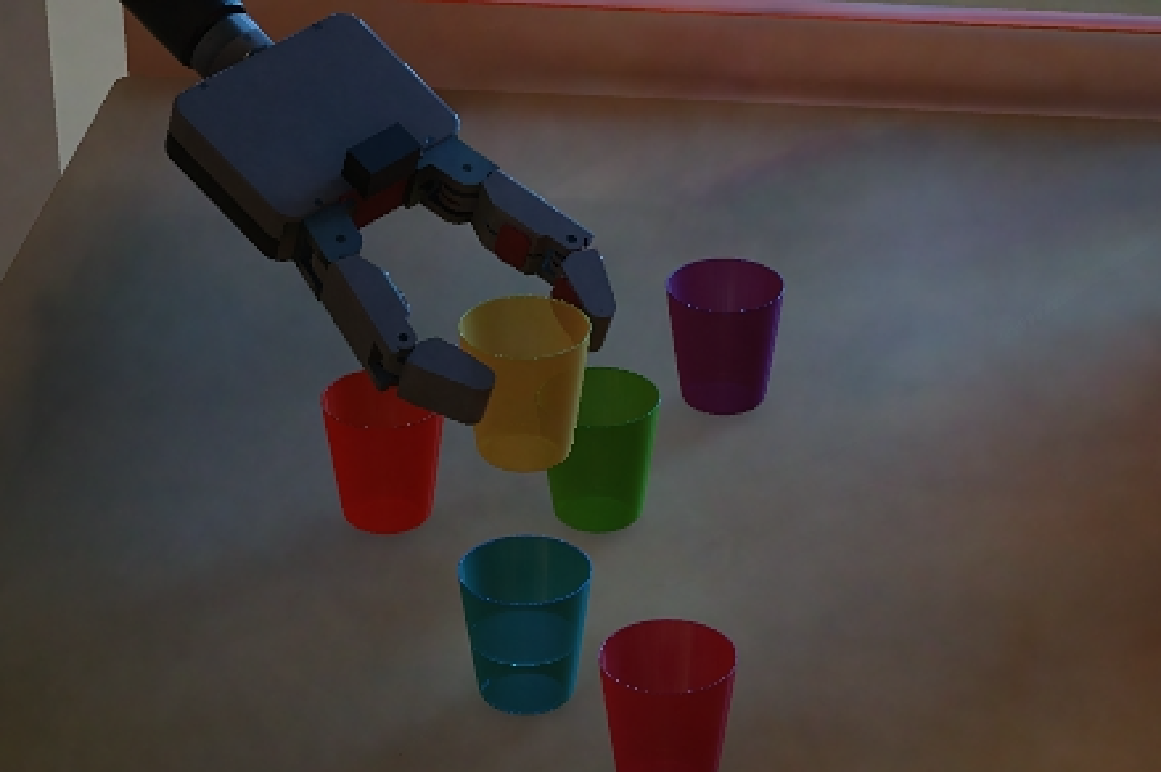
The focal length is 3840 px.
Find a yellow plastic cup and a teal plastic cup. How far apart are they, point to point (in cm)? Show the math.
Yellow plastic cup: pixel (524, 329), depth: about 227.5 cm
Teal plastic cup: pixel (522, 609), depth: about 217.3 cm
Gap across the image: about 16.7 cm
Depth gap = 227.5 - 217.3 = 10.2 cm
Distance = sqrt(gap across the image^2 + depth gap^2) = sqrt(16.7^2 + 10.2^2) = 19.6 cm
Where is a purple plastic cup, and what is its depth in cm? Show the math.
Pixel: (736, 334)
Edges: (725, 259), (725, 415)
Size in the image = 415 - 259 = 156 px
True size: about 10.6 cm
Distance from the camera = focal length * true size / size in the image = 3840 * 10.6 / 156 = 260.9 cm
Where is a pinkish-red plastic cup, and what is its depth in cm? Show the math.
Pixel: (673, 736)
Edges: (605, 712), (729, 712)
Size in the image = 729 - 605 = 124 px
True size: about 6.9 cm
Distance from the camera = focal length * true size / size in the image = 3840 * 6.9 / 124 = 213.7 cm
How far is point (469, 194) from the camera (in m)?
2.290
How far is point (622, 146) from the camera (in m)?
2.887
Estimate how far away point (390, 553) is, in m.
2.385
